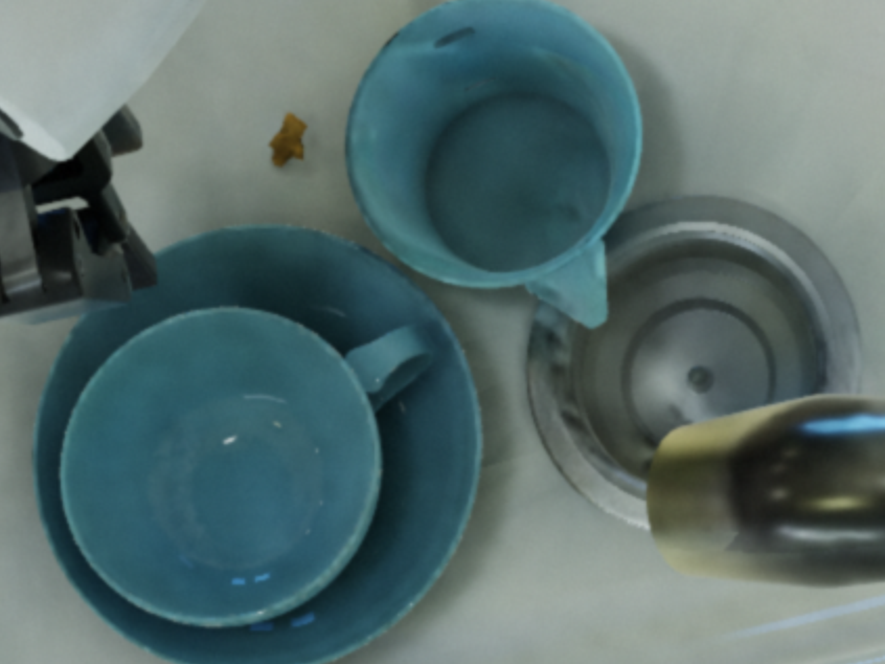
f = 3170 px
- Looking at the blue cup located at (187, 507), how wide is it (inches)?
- Probably around 4.0 inches.
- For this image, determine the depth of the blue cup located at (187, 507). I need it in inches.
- It's 41.1 inches away.
